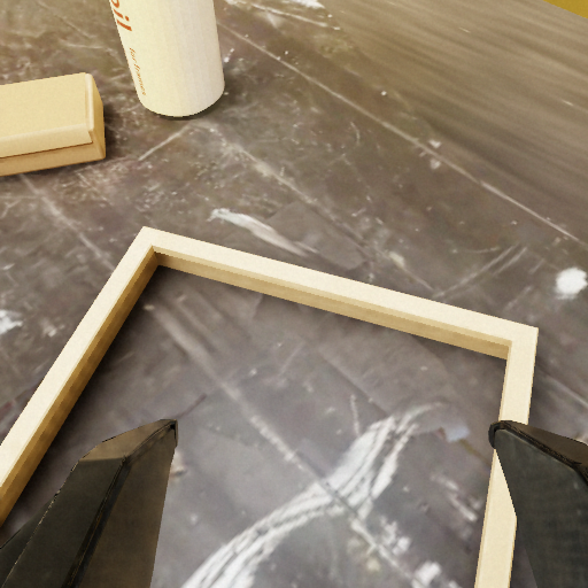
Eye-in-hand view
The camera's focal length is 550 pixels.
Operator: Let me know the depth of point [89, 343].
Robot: Estimated at 26.0 centimetres.
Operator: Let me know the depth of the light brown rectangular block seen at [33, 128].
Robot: Estimated at 34.2 centimetres.
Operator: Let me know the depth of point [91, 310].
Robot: Estimated at 27.0 centimetres.
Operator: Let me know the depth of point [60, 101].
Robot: Estimated at 35.6 centimetres.
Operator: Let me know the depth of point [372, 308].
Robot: Estimated at 27.2 centimetres.
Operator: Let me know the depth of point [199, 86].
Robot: Estimated at 37.4 centimetres.
